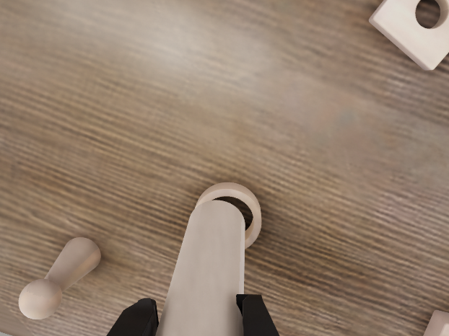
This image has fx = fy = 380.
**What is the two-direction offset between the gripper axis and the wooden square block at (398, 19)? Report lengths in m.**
Translate 0.097 m to the right and 0.097 m up.

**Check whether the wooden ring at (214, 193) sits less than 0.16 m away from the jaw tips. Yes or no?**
Yes.

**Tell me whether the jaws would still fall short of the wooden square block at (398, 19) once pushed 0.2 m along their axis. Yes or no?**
No.

